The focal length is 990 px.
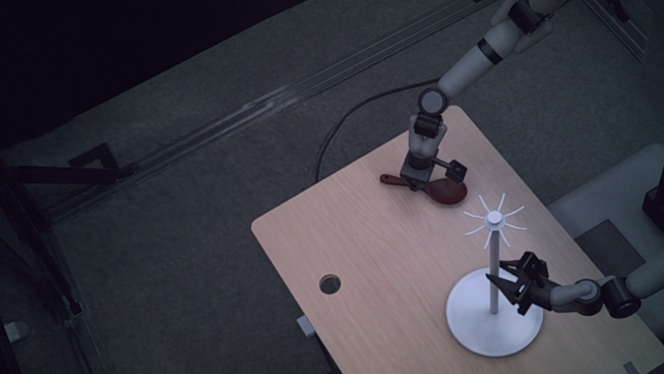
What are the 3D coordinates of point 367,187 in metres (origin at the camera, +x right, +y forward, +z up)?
(0.086, 2.367, -0.001)

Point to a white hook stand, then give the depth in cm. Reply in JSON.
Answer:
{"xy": [482, 306], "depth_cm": 216.0}

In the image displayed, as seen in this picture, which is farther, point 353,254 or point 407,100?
point 407,100

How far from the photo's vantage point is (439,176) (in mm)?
2353

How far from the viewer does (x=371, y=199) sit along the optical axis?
2.349 m

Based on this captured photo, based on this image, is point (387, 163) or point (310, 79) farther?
point (310, 79)

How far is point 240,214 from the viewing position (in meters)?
3.107

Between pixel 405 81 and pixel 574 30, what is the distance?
0.588 meters

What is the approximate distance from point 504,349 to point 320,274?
1.473 feet

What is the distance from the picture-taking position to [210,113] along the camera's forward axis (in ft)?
10.905

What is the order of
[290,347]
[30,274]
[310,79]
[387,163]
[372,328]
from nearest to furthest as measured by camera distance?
[372,328], [387,163], [290,347], [30,274], [310,79]

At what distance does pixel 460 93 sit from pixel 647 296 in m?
0.591

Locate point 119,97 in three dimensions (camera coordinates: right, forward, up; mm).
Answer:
(-733, 3414, 308)

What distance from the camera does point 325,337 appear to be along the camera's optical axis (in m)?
2.188

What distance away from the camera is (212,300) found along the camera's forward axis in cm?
296.9

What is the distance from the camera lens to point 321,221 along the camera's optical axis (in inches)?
92.05

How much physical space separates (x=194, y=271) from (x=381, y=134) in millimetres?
738

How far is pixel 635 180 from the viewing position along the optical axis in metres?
2.746
